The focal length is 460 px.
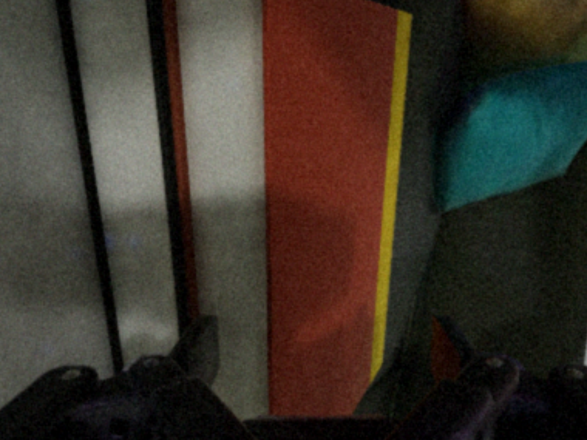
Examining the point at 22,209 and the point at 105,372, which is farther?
the point at 105,372

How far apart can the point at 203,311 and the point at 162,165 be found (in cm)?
6.4

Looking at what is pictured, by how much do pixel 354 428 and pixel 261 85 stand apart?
4.28 inches

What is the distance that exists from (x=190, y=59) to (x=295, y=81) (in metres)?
0.037

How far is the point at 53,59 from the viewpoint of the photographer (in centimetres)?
18.0

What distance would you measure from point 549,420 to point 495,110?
0.607 m

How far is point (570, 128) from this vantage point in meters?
0.701

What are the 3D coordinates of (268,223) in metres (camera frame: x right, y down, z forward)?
(-0.009, 0.001, 0.165)

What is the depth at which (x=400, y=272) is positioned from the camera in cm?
80.8

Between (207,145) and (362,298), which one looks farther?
(362,298)

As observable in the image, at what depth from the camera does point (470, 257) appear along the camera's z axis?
95.4 centimetres

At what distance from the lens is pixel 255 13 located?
0.149m

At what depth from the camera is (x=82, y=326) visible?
212mm

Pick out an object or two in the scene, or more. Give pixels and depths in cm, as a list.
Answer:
- teal pillow [476,145]: 67.7 cm
- book [132,91]: 17.9 cm

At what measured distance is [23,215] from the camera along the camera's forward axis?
181 mm

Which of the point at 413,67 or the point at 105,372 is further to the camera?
the point at 413,67

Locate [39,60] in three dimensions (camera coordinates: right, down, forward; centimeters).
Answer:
(-9.1, -5.7, 17.6)

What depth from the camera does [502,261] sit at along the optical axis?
93.4 cm
